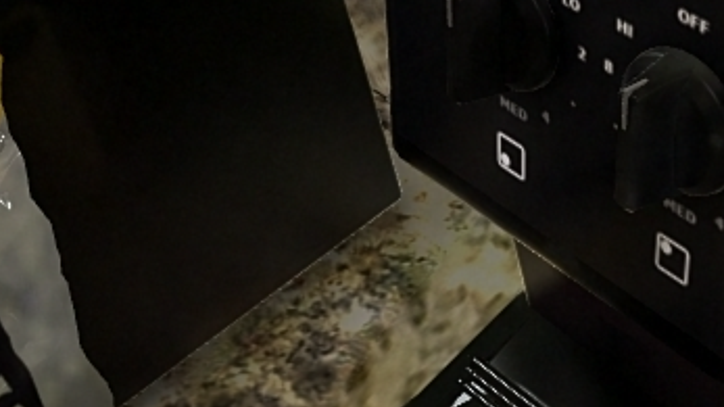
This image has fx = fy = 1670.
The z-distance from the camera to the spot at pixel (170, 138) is 728 mm.
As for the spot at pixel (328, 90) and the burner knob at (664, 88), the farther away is the spot at pixel (328, 90).
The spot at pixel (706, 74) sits 440 mm from the camera.
